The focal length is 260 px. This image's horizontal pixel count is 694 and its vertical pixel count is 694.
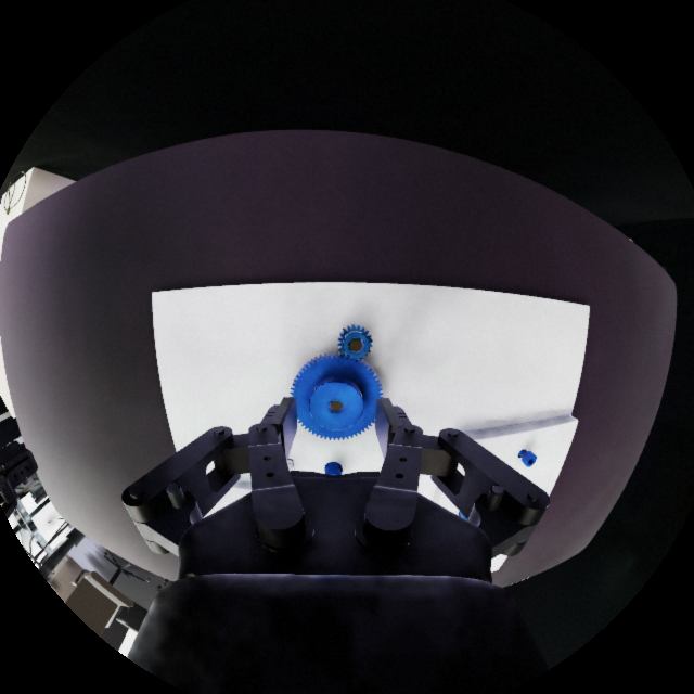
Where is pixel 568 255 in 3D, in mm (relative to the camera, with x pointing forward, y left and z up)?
(172, -206, 85)

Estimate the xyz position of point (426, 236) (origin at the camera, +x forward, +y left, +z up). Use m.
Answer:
(0.168, -0.056, 0.077)

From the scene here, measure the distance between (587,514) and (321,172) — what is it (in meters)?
0.614

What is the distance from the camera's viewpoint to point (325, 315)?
0.169 meters

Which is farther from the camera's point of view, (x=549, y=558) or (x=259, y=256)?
(x=549, y=558)

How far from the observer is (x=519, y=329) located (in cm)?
17.6

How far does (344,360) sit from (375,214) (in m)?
0.102

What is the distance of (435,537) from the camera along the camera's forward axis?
2.04 inches

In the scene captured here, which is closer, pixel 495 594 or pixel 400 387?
pixel 495 594

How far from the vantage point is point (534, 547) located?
0.826ft

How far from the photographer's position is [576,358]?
184 mm

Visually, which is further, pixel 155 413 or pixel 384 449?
pixel 155 413

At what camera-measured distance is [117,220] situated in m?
0.151

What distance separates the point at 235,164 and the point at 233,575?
0.221m

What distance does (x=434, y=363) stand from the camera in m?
0.178

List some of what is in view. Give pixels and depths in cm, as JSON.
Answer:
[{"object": "large blue round gear", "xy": [309, 390], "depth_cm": 16.8}, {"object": "small blue gear", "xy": [355, 334], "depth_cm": 15.2}]

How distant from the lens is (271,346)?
17.2cm

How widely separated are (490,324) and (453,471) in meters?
0.118
